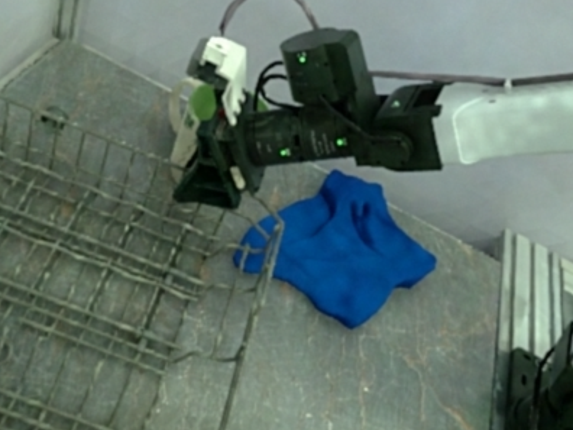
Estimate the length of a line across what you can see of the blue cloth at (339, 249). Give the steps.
True span ≈ 17.0 cm
Opposite edges: (302, 199), (382, 305)
Span in pixels = √((382 - 302)² + (305 - 199)²) = 133 px
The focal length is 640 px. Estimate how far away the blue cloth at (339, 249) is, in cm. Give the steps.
Distance from the camera = focal length × true span / span in pixels = 640 × 17.0 / 133 = 81.8 cm
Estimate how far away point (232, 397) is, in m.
0.553
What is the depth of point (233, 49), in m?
0.618
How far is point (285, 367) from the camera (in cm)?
68.8
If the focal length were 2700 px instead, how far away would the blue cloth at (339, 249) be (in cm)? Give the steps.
Distance from the camera = focal length × true span / span in pixels = 2700 × 17.0 / 133 = 345.1 cm
